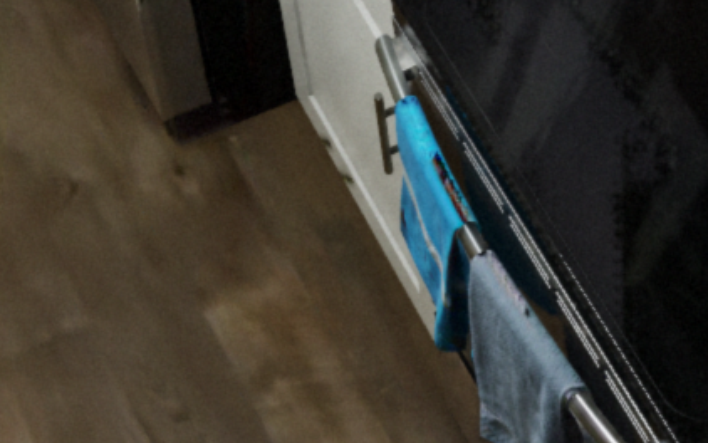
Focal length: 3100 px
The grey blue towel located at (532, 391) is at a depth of 3.5 m.
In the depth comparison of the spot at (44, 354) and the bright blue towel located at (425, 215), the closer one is the bright blue towel located at (425, 215).
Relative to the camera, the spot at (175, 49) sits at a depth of 4.5 m.
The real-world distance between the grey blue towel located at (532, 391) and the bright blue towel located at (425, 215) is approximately 0.3 m.
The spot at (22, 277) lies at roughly 4.6 m from the camera.
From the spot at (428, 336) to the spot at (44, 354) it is 0.6 m.
